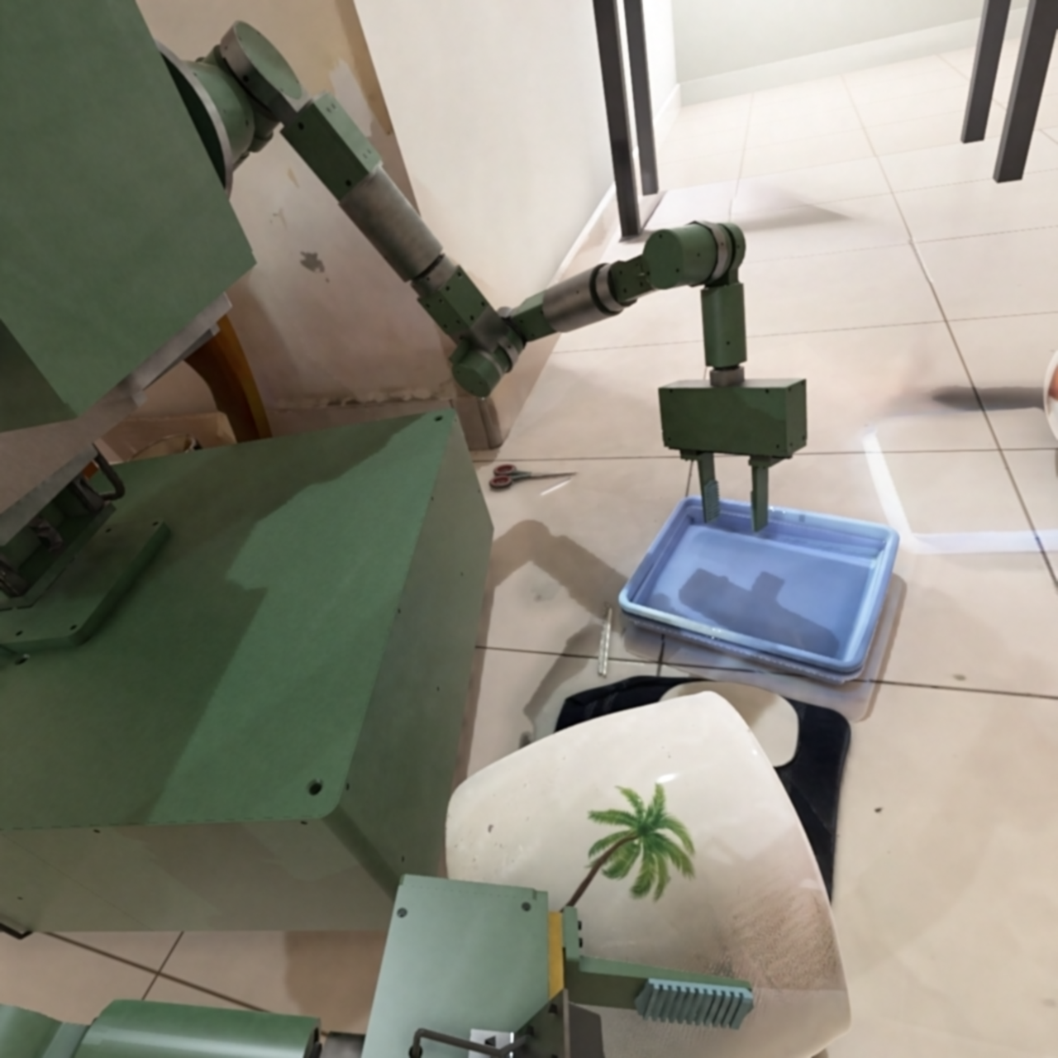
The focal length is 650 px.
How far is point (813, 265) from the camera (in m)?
1.48
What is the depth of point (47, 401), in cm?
36.2
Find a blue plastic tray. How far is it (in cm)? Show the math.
Pixel: (798, 593)
Opposite edges: (653, 540), (882, 603)
Apparent span = √((882 − 653)² + (603 − 540)²) = 238 px
Physical span ≈ 26.3 cm
Distance = focal length × physical span ÷ apparent span = 650 × 26.3 ÷ 238 = 71.8 cm
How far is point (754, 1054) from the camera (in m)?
0.36
